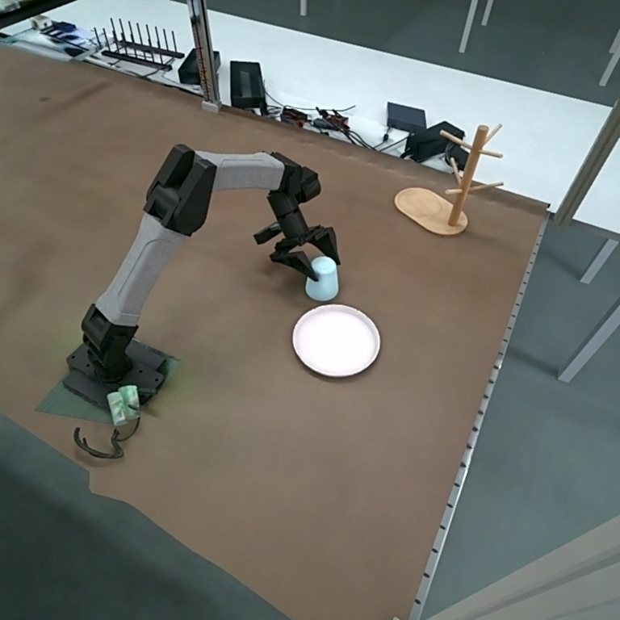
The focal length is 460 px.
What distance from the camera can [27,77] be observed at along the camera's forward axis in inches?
68.51

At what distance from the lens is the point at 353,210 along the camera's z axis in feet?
4.183

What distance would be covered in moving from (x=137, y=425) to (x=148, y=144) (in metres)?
0.983

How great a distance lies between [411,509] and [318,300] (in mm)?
483

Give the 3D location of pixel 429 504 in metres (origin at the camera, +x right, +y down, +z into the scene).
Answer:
(0.201, 0.328, 0.778)

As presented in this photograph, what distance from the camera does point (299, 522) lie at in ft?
2.476

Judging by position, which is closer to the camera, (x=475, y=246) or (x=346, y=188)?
(x=475, y=246)

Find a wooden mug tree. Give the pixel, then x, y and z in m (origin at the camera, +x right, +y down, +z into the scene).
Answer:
[444, 214], at (0.368, -0.262, 1.259)

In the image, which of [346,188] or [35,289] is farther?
[346,188]

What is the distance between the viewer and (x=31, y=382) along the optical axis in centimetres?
91.0

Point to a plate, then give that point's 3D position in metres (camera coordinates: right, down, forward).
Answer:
(338,354), at (0.060, 0.094, 0.964)

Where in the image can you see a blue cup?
(321, 288)

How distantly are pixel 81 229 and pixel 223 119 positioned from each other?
0.652 metres

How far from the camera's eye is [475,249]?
1185 mm

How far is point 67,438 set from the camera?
83.7 cm

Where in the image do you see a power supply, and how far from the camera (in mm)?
(242, 94), 1616 mm

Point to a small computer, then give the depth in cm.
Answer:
(397, 112), 159.4 cm

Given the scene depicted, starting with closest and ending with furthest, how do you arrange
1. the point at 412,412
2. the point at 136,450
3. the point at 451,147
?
1. the point at 136,450
2. the point at 412,412
3. the point at 451,147

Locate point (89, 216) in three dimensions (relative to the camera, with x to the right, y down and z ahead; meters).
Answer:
(-0.591, -0.250, 1.233)

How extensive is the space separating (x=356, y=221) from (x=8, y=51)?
1.711 meters

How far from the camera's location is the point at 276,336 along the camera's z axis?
0.994m

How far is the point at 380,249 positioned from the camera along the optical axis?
117.7cm

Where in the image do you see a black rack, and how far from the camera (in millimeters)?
[141, 60], 1836 millimeters
